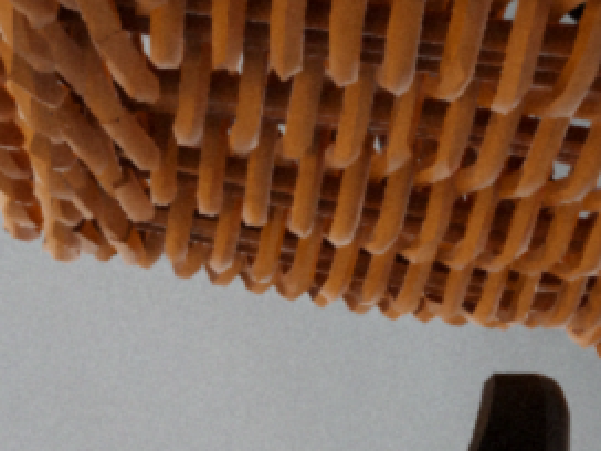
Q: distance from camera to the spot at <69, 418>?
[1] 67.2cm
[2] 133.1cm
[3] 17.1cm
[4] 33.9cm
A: [4] 33.9cm
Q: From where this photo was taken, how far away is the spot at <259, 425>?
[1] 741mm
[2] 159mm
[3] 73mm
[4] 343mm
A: [4] 343mm
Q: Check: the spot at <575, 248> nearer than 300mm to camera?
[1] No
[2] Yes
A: [2] Yes
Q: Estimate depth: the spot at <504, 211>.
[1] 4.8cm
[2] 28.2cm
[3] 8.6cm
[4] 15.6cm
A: [4] 15.6cm
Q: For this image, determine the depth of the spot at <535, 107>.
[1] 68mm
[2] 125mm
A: [2] 125mm
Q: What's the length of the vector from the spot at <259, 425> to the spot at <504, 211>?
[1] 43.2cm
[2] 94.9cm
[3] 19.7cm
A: [3] 19.7cm
